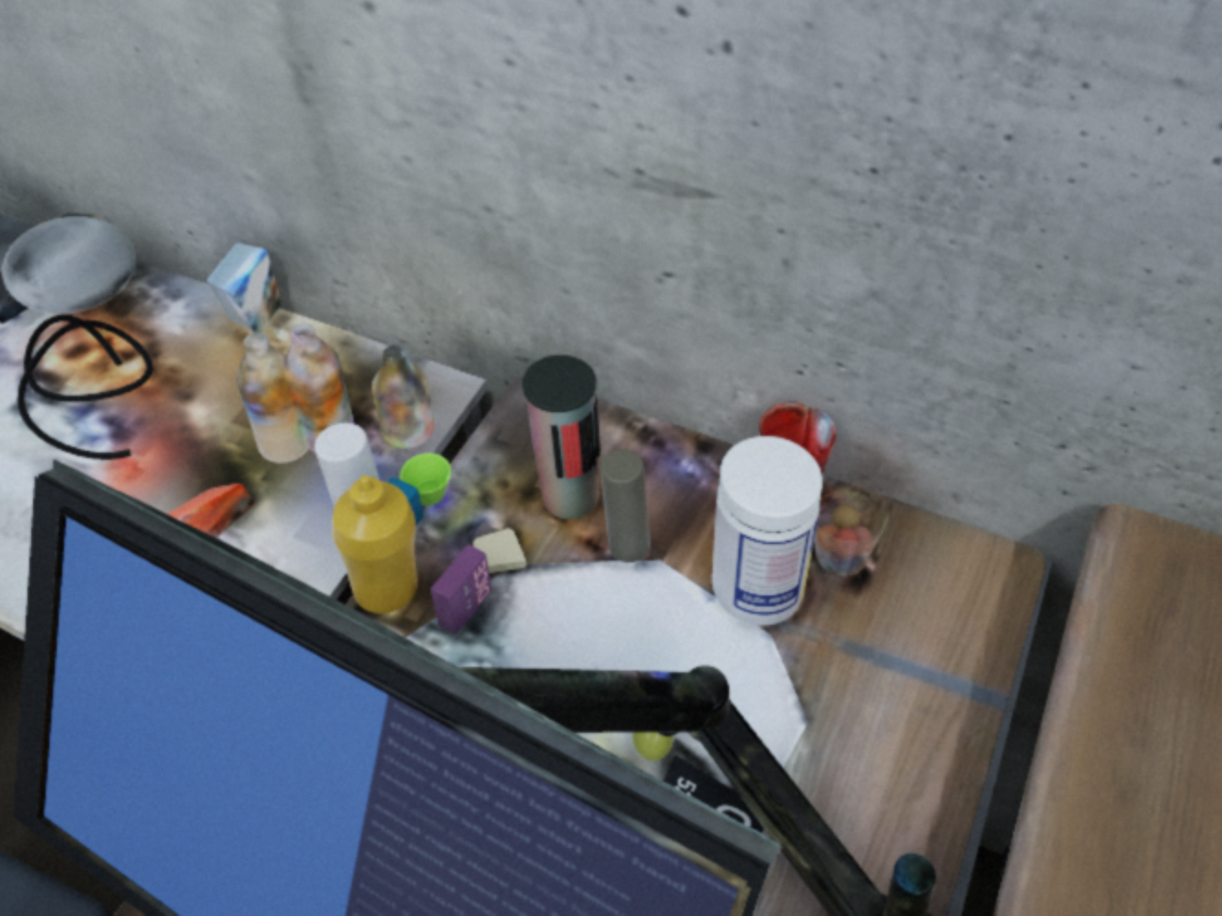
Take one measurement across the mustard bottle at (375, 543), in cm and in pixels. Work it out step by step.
True size ≈ 8.4 cm
Endpoints: (335, 545), (413, 542)
Apparent size = √((413 - 335)² + (545 - 542)²) = 78 px
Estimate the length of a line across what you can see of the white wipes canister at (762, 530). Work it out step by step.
True size ≈ 10.8 cm
Endpoints: (714, 526), (814, 535)
Apparent size = √((814 - 714)² + (535 - 526)²) = 100 px
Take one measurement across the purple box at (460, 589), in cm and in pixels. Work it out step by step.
True size ≈ 8.8 cm
Endpoints: (437, 618), (487, 557)
Apparent size = √((487 - 437)² + (618 - 557)²) = 79 px
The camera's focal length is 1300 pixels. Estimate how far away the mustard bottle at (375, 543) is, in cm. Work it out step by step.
Distance = focal length · true size / apparent size = 1300 · 8.4 / 78 = 140.0 cm
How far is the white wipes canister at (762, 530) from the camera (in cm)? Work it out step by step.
Distance = focal length · true size / apparent size = 1300 · 10.8 / 100 = 140.4 cm
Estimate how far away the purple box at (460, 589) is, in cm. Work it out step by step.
Distance = focal length · true size / apparent size = 1300 · 8.8 / 79 = 144.8 cm
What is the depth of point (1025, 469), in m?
1.477
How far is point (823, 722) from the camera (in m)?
1.388
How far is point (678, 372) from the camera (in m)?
1.628
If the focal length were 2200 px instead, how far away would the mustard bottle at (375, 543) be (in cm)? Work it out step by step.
Distance = focal length · true size / apparent size = 2200 · 8.4 / 78 = 236.9 cm
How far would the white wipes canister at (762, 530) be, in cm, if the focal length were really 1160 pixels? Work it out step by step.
Distance = focal length · true size / apparent size = 1160 · 10.8 / 100 = 125.3 cm
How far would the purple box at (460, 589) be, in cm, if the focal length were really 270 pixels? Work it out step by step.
Distance = focal length · true size / apparent size = 270 · 8.8 / 79 = 30.1 cm
